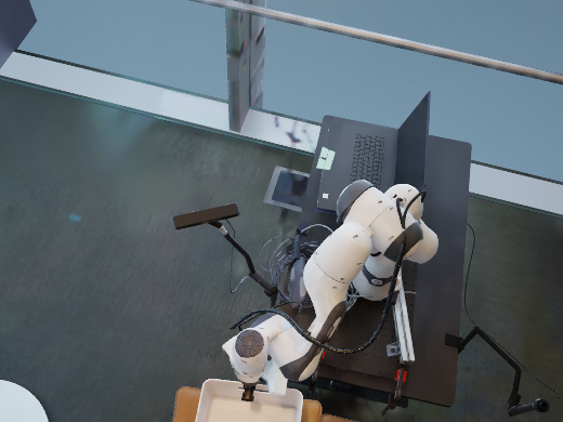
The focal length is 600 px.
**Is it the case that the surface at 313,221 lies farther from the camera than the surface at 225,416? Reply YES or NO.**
YES

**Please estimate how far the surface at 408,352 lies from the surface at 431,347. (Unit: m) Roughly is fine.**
0.1 m

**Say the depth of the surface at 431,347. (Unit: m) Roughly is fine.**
2.0 m

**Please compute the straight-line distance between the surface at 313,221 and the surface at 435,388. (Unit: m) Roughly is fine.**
0.7 m

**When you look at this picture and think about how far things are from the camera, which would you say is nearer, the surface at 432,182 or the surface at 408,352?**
the surface at 408,352

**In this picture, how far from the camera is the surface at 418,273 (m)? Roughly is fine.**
2.1 m

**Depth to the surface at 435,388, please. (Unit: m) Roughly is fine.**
1.9 m

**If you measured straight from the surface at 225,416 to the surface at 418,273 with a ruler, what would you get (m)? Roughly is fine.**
0.8 m

